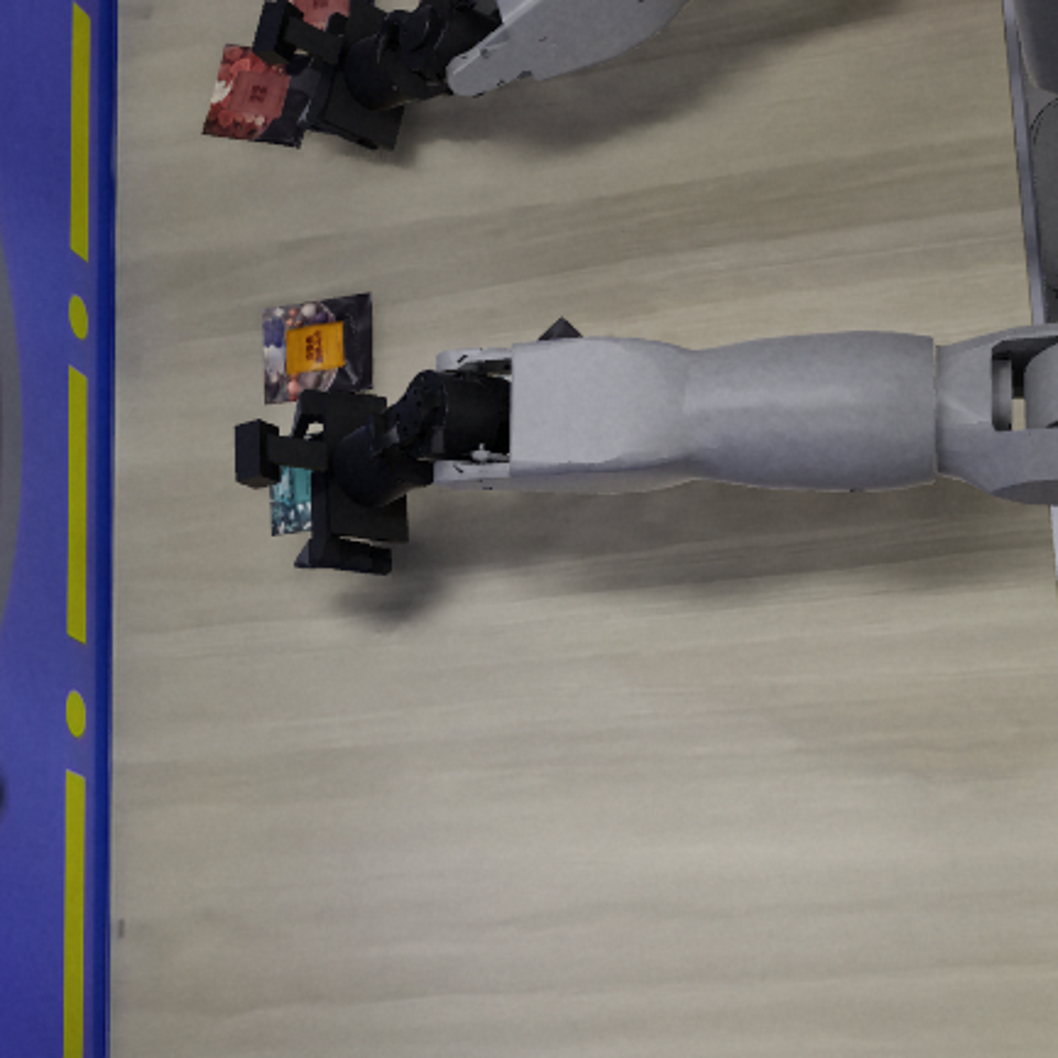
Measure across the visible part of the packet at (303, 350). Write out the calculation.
Actual span ≈ 9.0 cm
Opposite edges: (264, 356), (372, 340)
Apparent span = √((372 - 264)² + (356 - 340)²) = 109 px
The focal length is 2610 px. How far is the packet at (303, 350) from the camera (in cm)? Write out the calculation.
Depth = focal length · actual span / apparent span = 2610 · 9.0 / 109 = 215.5 cm
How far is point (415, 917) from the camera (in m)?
1.926
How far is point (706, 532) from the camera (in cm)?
192.0
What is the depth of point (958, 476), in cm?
169.2
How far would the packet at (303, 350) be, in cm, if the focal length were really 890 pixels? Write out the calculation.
Depth = focal length · actual span / apparent span = 890 · 9.0 / 109 = 73.5 cm
